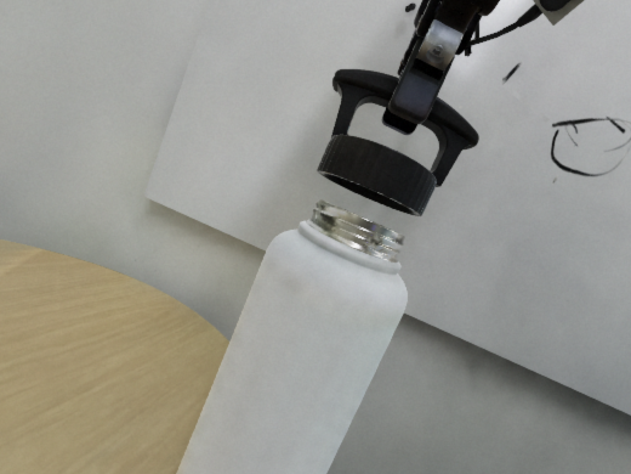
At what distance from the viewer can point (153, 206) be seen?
421mm

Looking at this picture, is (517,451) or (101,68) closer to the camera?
(517,451)

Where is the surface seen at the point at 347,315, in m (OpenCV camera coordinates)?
(0.016, 0.035, 0.106)

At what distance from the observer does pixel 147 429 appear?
21.7cm

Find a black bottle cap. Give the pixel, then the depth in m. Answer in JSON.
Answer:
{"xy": [368, 180], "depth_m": 0.109}

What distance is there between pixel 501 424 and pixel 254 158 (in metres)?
0.550

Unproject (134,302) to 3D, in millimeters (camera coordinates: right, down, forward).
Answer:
(-241, 87, 358)

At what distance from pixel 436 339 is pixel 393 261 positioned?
303mm

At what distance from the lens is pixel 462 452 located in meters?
0.357

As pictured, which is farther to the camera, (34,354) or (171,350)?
(171,350)

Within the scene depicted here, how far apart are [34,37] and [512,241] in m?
0.797

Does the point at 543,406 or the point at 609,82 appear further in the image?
the point at 543,406

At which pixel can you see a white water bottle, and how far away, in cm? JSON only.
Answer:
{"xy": [334, 349], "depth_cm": 10.9}

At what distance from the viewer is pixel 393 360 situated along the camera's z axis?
1.199 ft

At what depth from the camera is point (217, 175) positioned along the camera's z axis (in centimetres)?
36.6

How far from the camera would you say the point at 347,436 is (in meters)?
0.394

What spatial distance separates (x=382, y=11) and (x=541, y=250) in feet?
1.260

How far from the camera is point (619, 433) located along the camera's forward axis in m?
0.306

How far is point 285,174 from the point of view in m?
0.346
